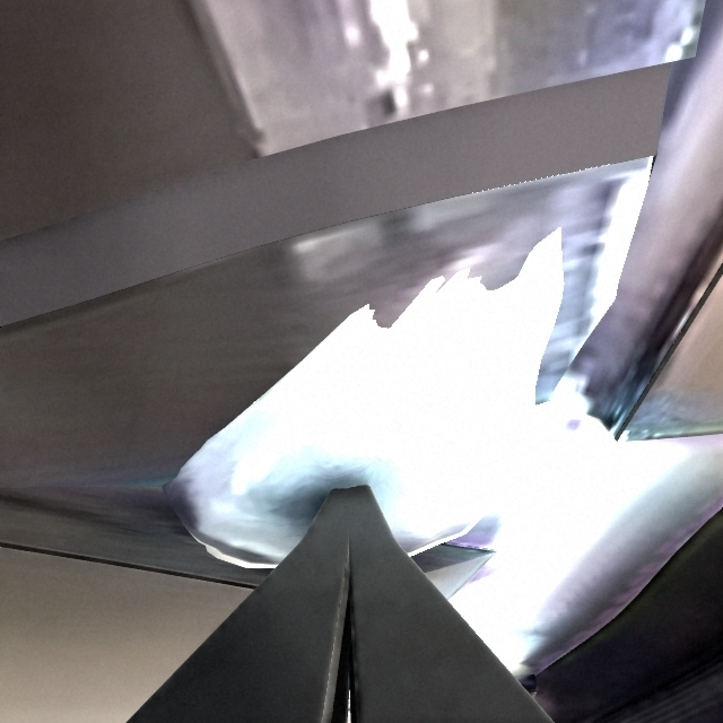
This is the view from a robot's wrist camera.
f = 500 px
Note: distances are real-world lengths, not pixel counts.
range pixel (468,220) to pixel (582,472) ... 87 mm
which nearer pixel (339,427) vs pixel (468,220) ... pixel (468,220)
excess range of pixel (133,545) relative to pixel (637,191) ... 40 mm
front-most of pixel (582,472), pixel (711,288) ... pixel (711,288)
